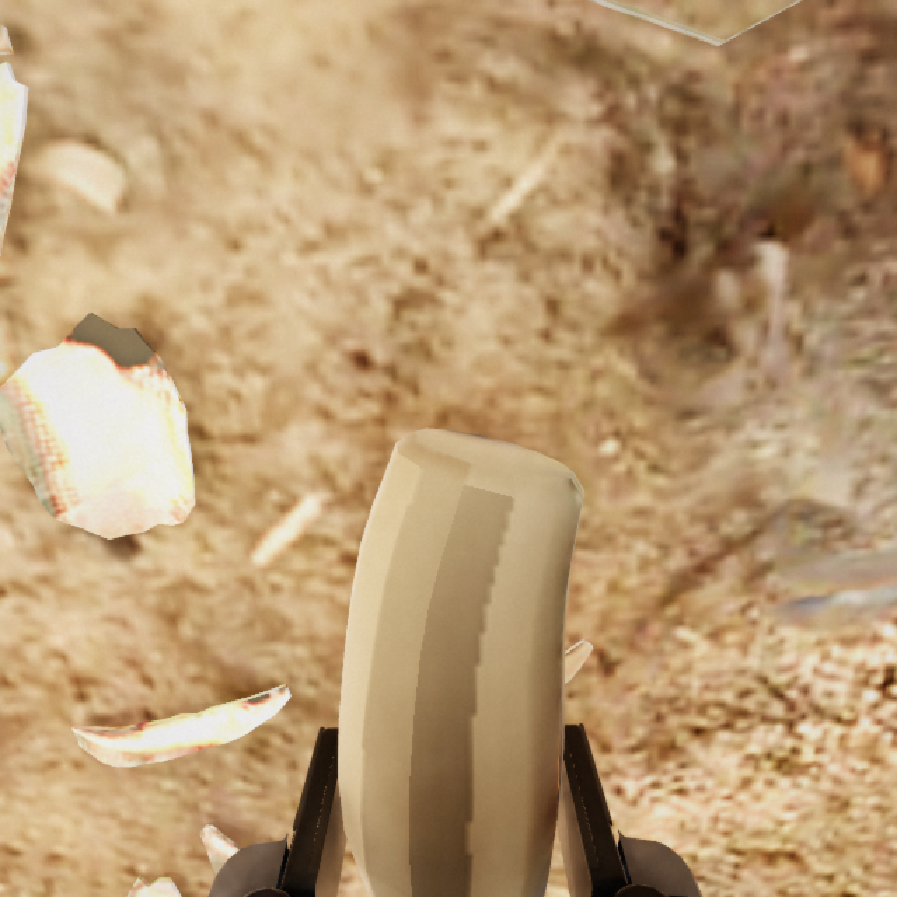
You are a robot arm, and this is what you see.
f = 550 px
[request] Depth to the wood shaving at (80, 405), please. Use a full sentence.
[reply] From the lens, the wood shaving at (80, 405) is about 12.3 centimetres away.
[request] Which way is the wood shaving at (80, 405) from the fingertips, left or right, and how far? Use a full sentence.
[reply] The TCP must translate sideways to align with the wood shaving at (80, 405), by 8.2 centimetres to the left.
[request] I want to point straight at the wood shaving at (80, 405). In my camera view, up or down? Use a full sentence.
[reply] Seen from the hand camera, aiming at the wood shaving at (80, 405) calls for a shift up.
